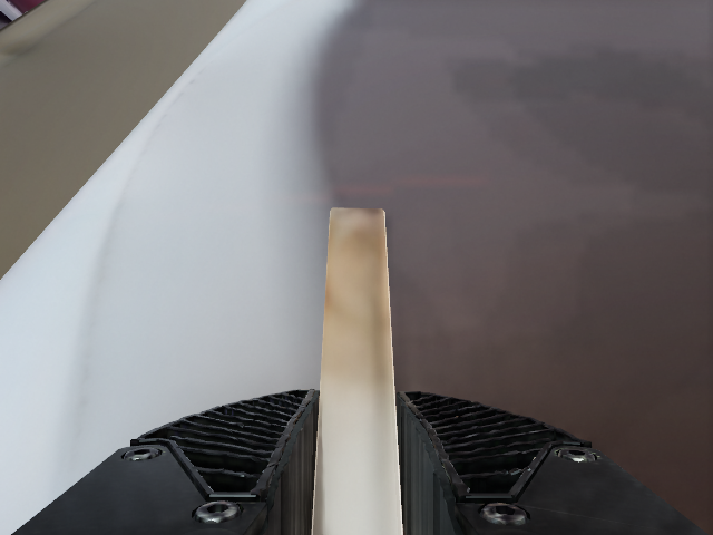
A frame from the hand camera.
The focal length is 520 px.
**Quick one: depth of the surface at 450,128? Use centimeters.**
~30.0 centimeters

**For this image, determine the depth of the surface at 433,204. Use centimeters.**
~25.2 centimeters

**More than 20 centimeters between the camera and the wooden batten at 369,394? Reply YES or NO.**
NO

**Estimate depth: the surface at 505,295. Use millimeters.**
~212 millimeters

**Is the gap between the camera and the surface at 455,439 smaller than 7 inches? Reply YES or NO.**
YES

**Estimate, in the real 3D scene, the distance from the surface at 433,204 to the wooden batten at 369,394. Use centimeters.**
~15.0 centimeters

